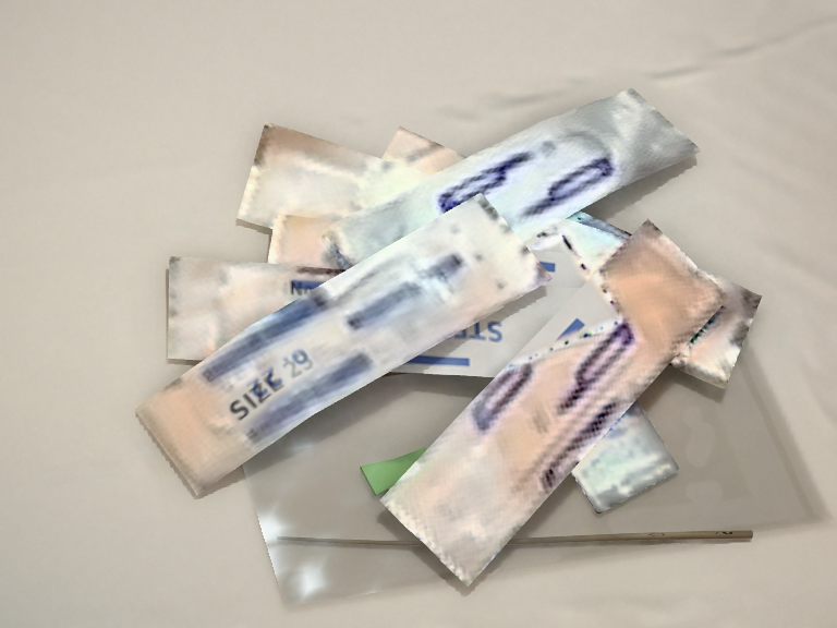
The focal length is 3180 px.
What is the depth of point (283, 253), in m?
0.695
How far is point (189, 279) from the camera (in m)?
0.687
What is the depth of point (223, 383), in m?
0.672
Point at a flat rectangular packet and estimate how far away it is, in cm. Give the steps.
Pixel: (476, 459)
Edges: (512, 359), (598, 440)
Apparent size = sqrt((598 - 512)^2 + (440 - 359)^2) = 118 px
Real size ≈ 2.5 cm
Depth = focal length * real size / apparent size = 3180 * 2.5 / 118 = 67.4 cm
